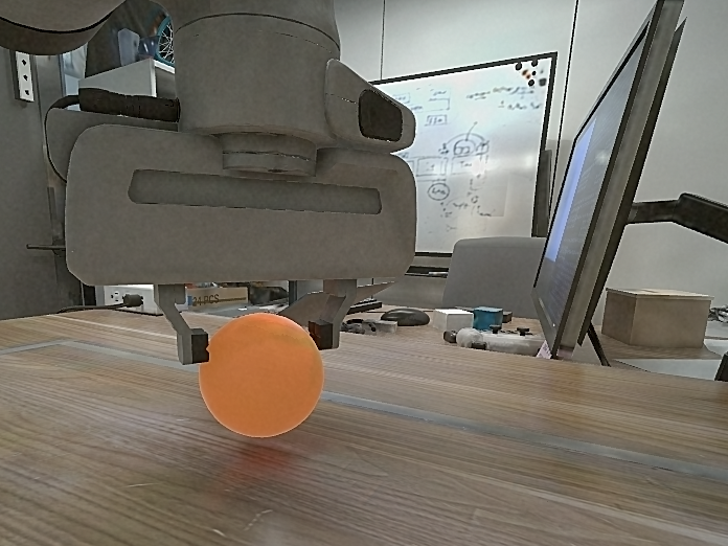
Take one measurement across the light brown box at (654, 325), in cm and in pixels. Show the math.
Real size ≈ 9.4 cm
Edge pixels: (653, 346), (657, 298)
Size in the image = √((657 − 653)² + (346 − 298)²) = 48 px
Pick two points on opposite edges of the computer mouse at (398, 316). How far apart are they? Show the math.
Real size ≈ 11.4 cm
Edge pixels: (380, 316), (428, 316)
Size in the image = 428 − 380 = 48 px
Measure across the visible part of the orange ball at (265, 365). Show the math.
Real size ≈ 7.3 cm
Edge pixels: (237, 432), (286, 318)
Size in the image = √((286 − 237)² + (432 − 318)²) = 124 px
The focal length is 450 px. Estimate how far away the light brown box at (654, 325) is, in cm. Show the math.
Depth = focal length × real size / size in the image = 450 × 9.4 / 48 = 88.1 cm
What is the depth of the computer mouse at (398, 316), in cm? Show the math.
Depth = focal length × real size / size in the image = 450 × 11.4 / 48 = 106.9 cm
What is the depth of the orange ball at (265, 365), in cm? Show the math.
Depth = focal length × real size / size in the image = 450 × 7.3 / 124 = 26.5 cm
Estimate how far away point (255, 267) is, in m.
0.250
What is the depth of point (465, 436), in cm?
31.8
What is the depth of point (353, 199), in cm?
27.2
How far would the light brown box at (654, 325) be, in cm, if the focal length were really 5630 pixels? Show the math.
Depth = focal length × real size / size in the image = 5630 × 9.4 / 48 = 1102.5 cm
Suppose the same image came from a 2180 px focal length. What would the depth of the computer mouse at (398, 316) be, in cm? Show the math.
Depth = focal length × real size / size in the image = 2180 × 11.4 / 48 = 517.8 cm
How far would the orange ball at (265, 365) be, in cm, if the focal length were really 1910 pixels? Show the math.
Depth = focal length × real size / size in the image = 1910 × 7.3 / 124 = 112.4 cm
